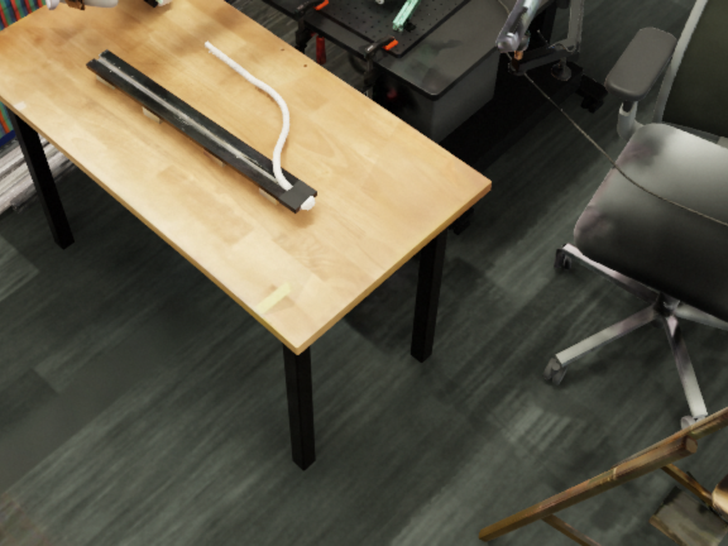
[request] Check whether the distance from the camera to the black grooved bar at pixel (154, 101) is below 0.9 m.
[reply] no
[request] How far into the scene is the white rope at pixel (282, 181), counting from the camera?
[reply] Roughly 2.17 m from the viewpoint.
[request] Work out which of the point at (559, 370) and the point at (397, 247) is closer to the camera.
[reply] That's the point at (397, 247).
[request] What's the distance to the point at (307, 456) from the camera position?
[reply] Around 2.60 m.
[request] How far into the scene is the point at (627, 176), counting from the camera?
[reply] Around 2.46 m.
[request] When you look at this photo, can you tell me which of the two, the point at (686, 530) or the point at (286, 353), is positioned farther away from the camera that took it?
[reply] The point at (686, 530) is the farther one.
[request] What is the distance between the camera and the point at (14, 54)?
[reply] It's roughly 2.49 m from the lens.
